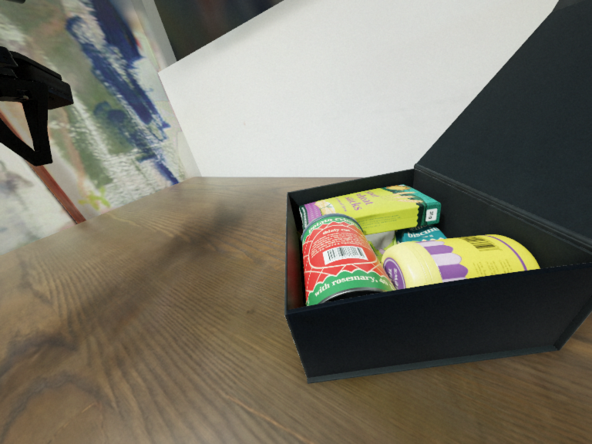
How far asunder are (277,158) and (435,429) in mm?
646

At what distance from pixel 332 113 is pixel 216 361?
53.1 cm

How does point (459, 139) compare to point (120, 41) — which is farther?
point (120, 41)

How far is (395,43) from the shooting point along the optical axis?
38.1 centimetres

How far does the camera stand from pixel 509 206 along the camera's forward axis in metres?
0.16

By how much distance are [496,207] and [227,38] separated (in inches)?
27.71

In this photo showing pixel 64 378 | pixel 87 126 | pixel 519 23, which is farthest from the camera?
pixel 87 126

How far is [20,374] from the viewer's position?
0.21 meters

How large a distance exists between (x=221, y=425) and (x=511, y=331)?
8.16 inches

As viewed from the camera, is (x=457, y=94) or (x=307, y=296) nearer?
(x=307, y=296)

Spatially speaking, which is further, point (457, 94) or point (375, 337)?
point (457, 94)

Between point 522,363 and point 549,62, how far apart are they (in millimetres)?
257

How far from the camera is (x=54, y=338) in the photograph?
0.788 feet

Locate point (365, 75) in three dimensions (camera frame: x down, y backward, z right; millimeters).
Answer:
(-309, -428, 147)

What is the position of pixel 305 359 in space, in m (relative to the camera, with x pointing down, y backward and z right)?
(0.096, -0.142, 0.007)

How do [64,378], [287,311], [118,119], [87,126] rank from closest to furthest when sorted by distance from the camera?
[287,311]
[64,378]
[87,126]
[118,119]

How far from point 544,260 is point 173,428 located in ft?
0.93

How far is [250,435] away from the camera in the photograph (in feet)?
0.44

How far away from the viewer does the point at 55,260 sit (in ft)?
1.39

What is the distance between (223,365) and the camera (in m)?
0.18

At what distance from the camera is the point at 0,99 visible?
182 millimetres

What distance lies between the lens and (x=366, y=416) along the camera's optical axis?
132 millimetres

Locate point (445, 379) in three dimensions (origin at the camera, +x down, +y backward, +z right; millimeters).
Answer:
(109, -141, 103)
